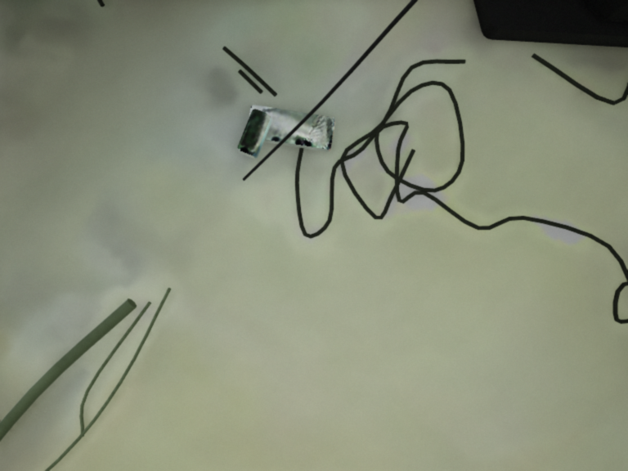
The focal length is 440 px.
Query: Give the depth of pixel (300, 114) relative to the camera. (Unit: inches) Number only.
Result: 30.7
Query: How far does pixel (585, 29) sit from pixel (273, 109), in inches? Number only.
Result: 22.1
Query: Give me the depth of pixel (327, 128). (Unit: inches) Number only.
Result: 30.6
Query: Calculate the distance from pixel (327, 128) to pixel (290, 111). (Unit: inches) Number only.
Result: 2.8
Query: What depth does the camera see pixel (290, 111) at, in inches? Number only.
Result: 30.7
Query: distance from camera to pixel (602, 34), in inches? Number only.
Result: 30.3
